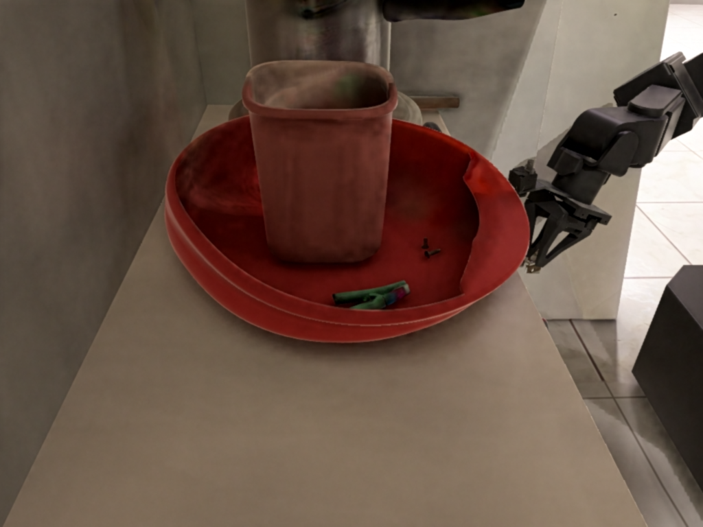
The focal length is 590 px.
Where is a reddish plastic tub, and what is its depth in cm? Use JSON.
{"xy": [303, 186], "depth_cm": 50.2}
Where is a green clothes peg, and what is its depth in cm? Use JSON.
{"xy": [377, 298], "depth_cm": 47.7}
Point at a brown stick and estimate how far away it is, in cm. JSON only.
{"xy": [432, 101], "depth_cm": 86.3}
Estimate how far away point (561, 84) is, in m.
1.142
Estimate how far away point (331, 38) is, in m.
0.638
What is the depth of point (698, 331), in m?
0.935
